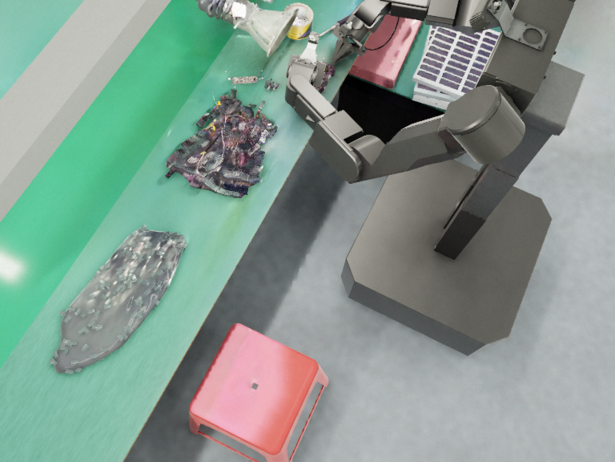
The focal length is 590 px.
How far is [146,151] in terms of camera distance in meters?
1.636

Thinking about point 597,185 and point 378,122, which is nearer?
point 378,122

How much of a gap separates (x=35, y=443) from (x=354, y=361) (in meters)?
1.154

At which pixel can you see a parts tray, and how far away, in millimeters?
(417, 91), 2089 millimeters

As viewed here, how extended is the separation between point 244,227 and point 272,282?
0.757 metres

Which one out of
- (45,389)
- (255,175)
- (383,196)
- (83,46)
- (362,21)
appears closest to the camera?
(83,46)

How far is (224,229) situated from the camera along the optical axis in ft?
5.103

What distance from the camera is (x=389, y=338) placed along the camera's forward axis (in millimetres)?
2222

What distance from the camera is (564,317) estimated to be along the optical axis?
227.8 cm

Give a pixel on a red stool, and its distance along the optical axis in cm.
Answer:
(235, 414), 166.9 cm

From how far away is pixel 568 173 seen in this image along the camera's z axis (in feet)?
8.261

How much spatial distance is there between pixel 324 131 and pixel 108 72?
2.720 feet

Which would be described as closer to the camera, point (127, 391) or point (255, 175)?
point (127, 391)

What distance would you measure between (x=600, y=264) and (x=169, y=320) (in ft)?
5.779

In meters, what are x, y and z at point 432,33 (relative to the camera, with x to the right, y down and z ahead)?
(0.461, -0.730, 2.194)

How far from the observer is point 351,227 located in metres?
2.387

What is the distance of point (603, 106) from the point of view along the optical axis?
2655 millimetres

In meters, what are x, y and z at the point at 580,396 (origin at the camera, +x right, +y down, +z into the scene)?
(0.999, 0.604, 2.167)

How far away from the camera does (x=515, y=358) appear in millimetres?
2212
